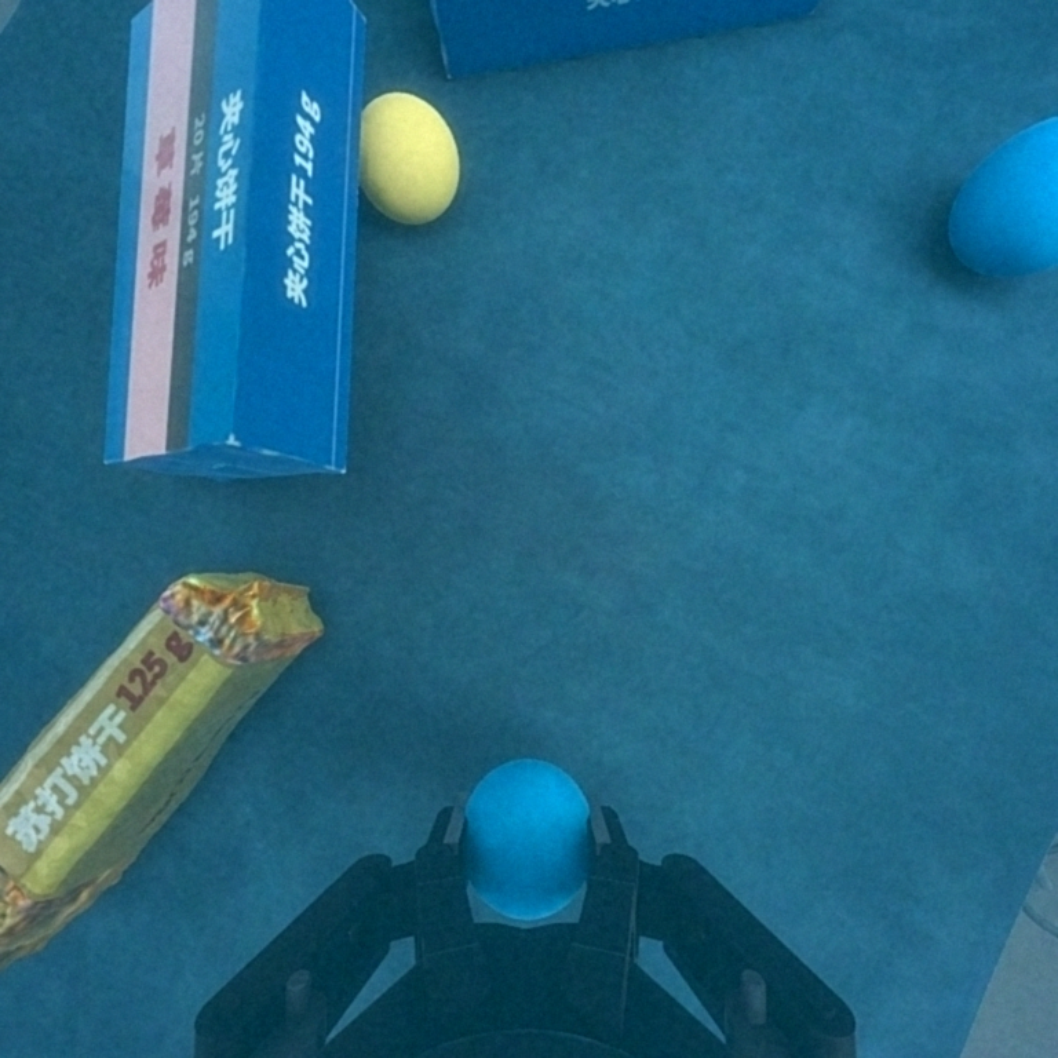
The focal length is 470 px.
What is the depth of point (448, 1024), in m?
0.09
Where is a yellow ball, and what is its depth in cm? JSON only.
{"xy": [419, 154], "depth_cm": 20.8}
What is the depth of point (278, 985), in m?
0.10
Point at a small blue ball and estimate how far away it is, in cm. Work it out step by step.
Pixel: (510, 871)
Opposite edges: (467, 839), (586, 839)
Apparent size = 586 − 467 = 119 px
True size ≈ 4.1 cm
Distance from the camera = focal length × true size / apparent size = 470 × 4.1 / 119 = 16.2 cm
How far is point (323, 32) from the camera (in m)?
0.19
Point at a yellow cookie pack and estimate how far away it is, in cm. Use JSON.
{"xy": [113, 780], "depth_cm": 18.1}
